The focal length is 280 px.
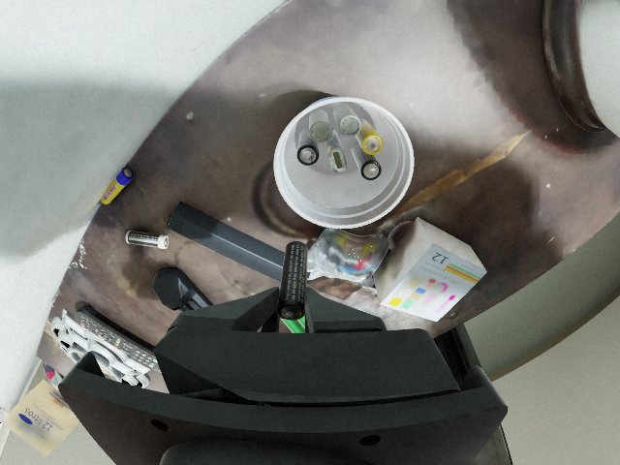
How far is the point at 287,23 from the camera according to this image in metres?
0.166

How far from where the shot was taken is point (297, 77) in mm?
190

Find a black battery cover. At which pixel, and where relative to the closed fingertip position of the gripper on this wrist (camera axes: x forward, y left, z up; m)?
(260, 254), offset (0.124, 0.039, 0.013)

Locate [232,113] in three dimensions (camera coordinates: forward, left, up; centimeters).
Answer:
(20.5, 6.2, 9.4)

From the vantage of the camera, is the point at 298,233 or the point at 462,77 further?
the point at 298,233

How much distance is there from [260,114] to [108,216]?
0.206m

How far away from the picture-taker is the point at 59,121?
0.067 m

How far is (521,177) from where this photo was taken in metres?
0.230

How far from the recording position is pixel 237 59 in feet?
0.592

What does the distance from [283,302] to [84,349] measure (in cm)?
52.1

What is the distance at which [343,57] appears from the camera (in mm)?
181

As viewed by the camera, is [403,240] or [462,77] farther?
[403,240]

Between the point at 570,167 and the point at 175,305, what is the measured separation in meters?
0.480

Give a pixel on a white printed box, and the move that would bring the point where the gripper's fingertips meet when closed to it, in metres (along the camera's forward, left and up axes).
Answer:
(421,285), offset (0.102, -0.114, -0.015)

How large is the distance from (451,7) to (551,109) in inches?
5.63

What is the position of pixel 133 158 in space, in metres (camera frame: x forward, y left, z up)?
(0.222, 0.165, 0.069)

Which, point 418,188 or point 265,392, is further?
point 418,188

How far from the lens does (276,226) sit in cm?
26.4

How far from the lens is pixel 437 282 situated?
24.7 centimetres
